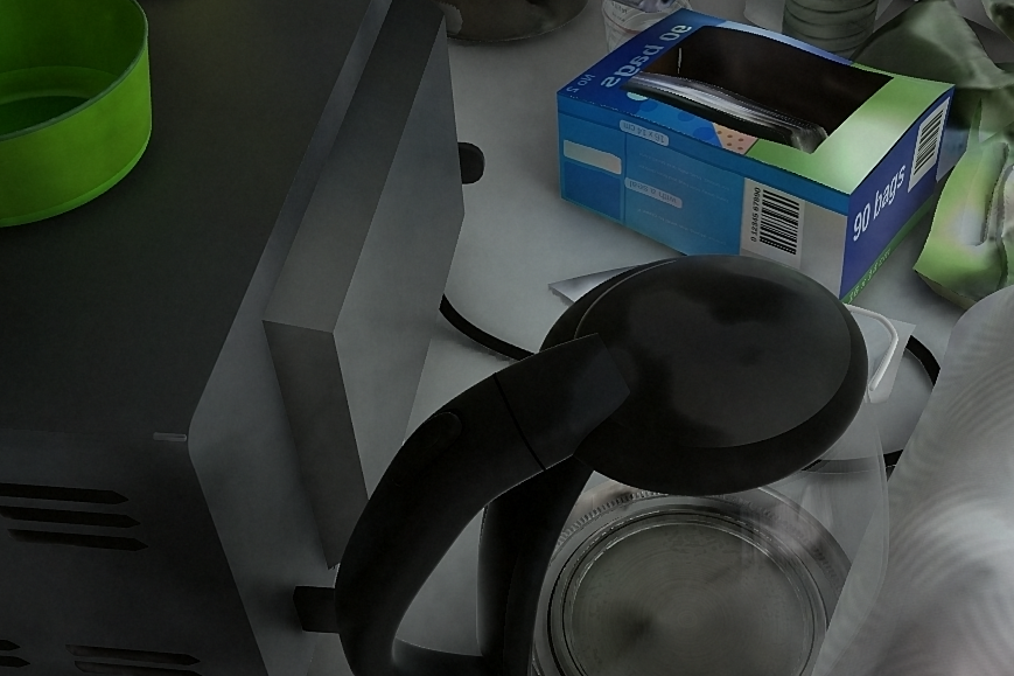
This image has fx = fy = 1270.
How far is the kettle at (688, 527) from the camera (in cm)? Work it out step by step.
Actual size ≈ 17.7 cm
Opposite edges: (425, 419), (873, 604)
Apparent size = √((873 − 425)² + (604 − 419)²) = 485 px
Depth = focal length × actual size / apparent size = 1270 × 17.7 / 485 = 46.3 cm
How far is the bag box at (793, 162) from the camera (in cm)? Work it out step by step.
Actual size ≈ 23.4 cm
Opposite edges: (556, 94), (932, 203)
Apparent size = √((932 − 556)² + (203 − 94)²) = 391 px
Depth = focal length × actual size / apparent size = 1270 × 23.4 / 391 = 76.0 cm
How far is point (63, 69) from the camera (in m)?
0.530
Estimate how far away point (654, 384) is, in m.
0.414
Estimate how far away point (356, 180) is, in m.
0.528
